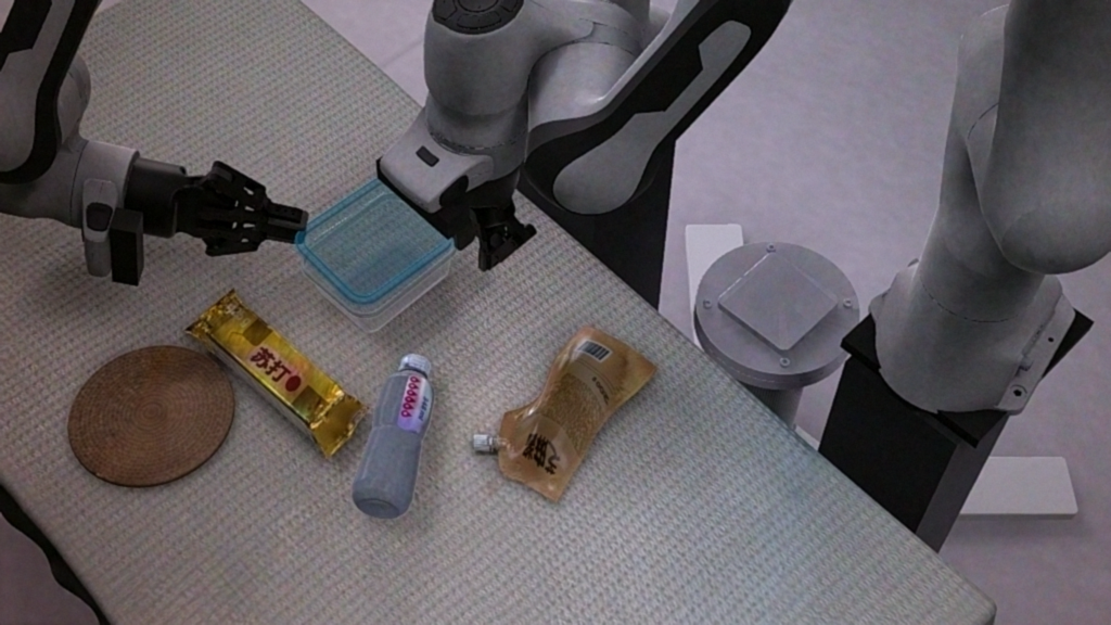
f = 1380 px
Is the brown round coaster's width under 0.4 meters? (yes/no)
Yes.
What's the translucent plastic bottle seen at column 385, row 462's width? Reply in plain English.
Best guess: 0.05 meters.
Depth of the translucent plastic bottle seen at column 385, row 462 from the viewer? Reply in plain English.
Looks like 1.29 meters.
Can you estimate how long the translucent plastic bottle seen at column 385, row 462 is? Reply in plain English.
That's around 0.15 meters.
depth from camera for the brown round coaster
Reply in plain English.
It's roughly 1.37 meters from the lens.
